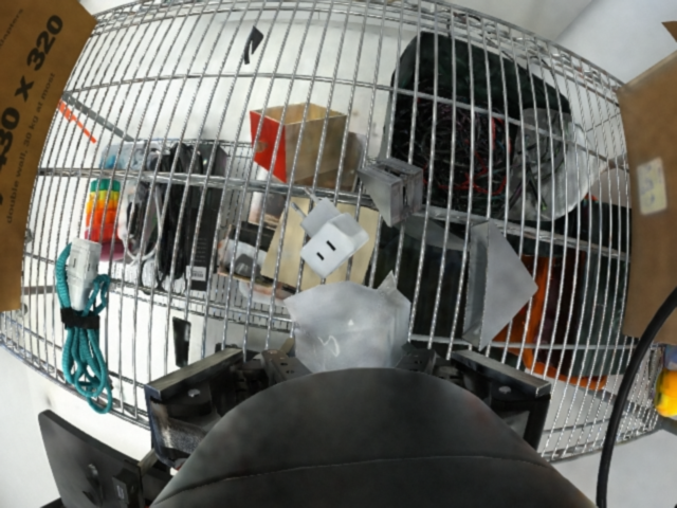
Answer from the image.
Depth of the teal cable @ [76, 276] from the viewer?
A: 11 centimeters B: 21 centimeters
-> B
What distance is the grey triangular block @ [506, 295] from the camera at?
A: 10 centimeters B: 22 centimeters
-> B
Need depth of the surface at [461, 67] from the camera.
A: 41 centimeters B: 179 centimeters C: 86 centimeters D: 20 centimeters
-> A
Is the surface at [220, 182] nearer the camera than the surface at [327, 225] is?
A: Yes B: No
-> B
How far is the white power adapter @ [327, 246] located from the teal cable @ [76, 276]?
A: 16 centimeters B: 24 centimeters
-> B
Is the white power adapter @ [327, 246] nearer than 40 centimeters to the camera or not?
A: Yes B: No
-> A
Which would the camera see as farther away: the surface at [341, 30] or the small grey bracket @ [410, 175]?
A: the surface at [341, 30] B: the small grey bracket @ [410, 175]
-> A
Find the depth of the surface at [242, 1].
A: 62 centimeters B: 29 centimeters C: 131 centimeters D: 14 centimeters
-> B
